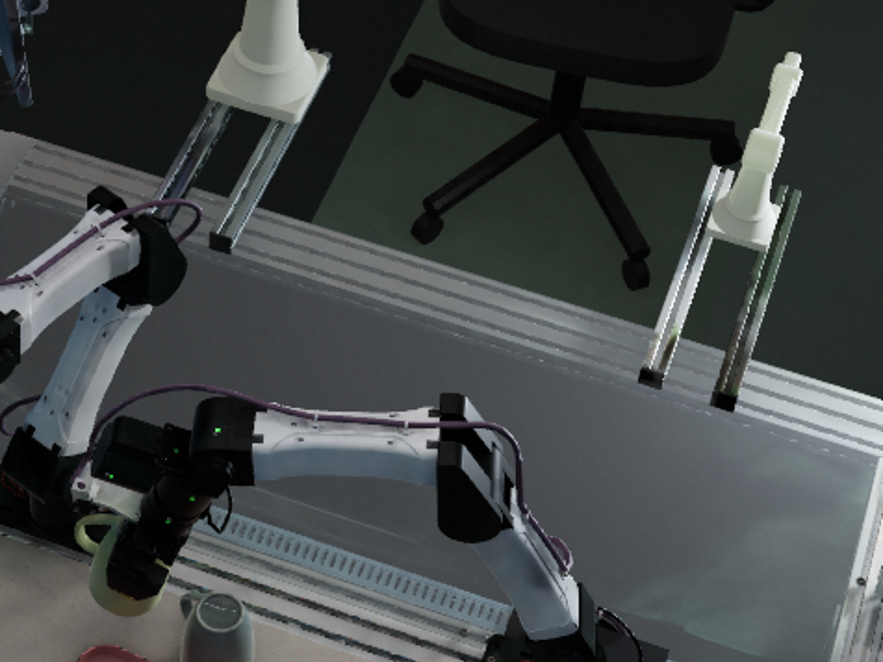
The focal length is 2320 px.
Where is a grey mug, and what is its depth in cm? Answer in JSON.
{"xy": [227, 625], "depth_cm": 245.5}
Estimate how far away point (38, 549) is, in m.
2.627
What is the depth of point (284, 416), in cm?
224.7
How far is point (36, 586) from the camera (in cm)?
259.4
